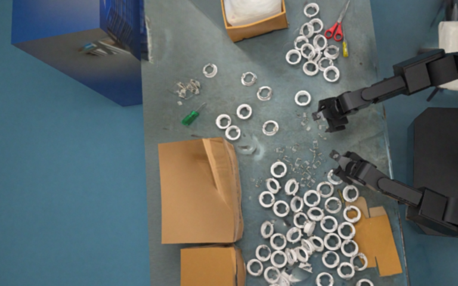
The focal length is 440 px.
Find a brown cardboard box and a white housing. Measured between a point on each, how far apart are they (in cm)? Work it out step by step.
Brown cardboard box: pixel (206, 165), depth ≈ 161.9 cm
White housing: pixel (346, 190), depth ≈ 166.5 cm
Offset across the image ≈ 53.1 cm
Depth offset = 166.5 − 161.9 = 4.6 cm
Straight-line distance = √(offset across the image² + depth offset²) = √(53.1² + 4.6²) = 53.3 cm
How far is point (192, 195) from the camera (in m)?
1.607
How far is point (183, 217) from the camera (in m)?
1.598
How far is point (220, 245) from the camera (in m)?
1.594
